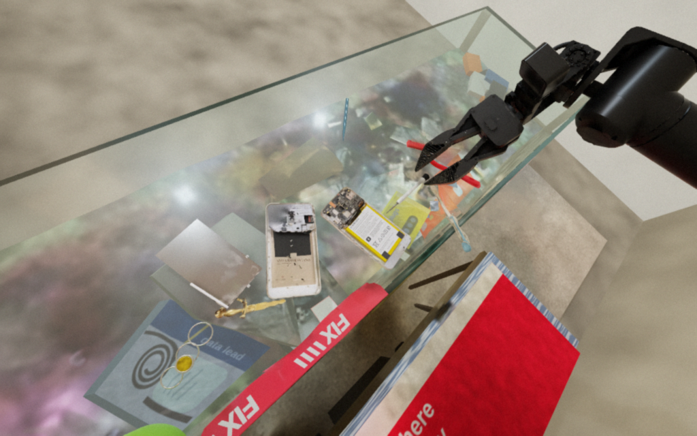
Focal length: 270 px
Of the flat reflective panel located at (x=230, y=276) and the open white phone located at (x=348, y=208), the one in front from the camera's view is the flat reflective panel.
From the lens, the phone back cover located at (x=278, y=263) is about 41.4 cm away.
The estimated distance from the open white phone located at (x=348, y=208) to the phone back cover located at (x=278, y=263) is 15.2 cm.
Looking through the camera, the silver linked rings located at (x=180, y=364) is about 33.6 cm away.
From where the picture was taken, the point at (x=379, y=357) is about 127.5 cm away.
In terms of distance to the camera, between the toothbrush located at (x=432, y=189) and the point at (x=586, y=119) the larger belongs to the toothbrush located at (x=432, y=189).
